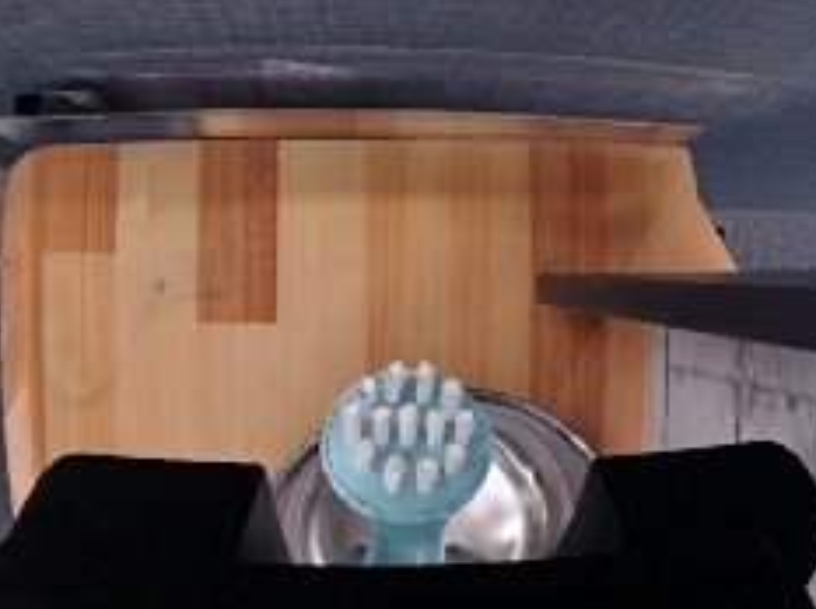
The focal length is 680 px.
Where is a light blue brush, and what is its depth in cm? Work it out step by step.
Position in the image: (425, 435)
Endpoints: (371, 376), (445, 524)
Apparent span = sqrt((445 - 371)^2 + (524 - 376)^2) = 165 px
True span: about 3.8 cm
Depth = focal length * true span / apparent span = 680 * 3.8 / 165 = 15.7 cm
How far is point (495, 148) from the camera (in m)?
0.242
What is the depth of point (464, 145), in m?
0.241
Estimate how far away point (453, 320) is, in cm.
23.7
